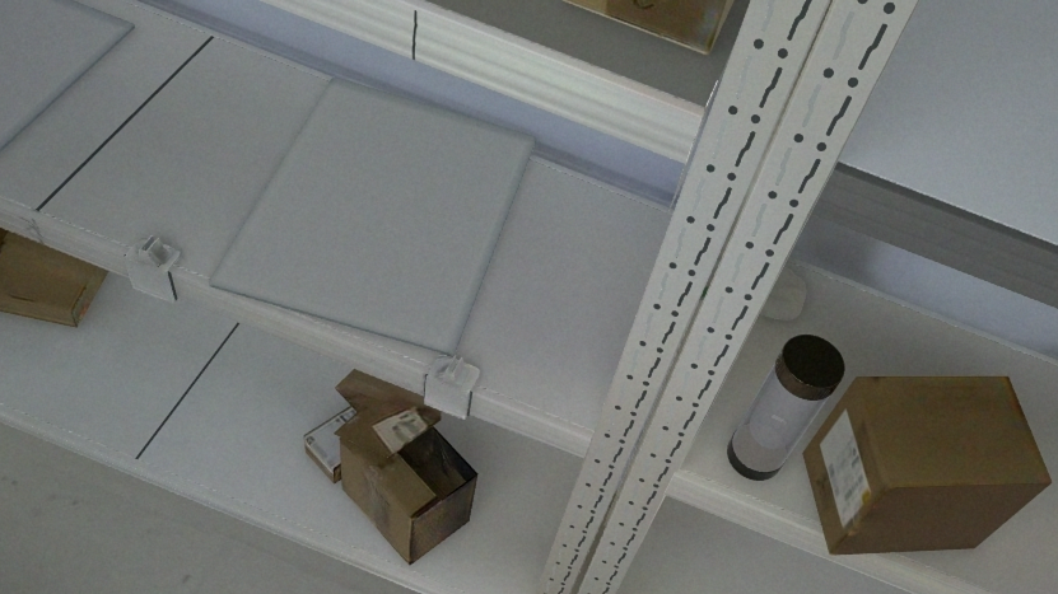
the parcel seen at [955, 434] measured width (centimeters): 25.4
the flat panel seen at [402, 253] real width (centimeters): 29.6
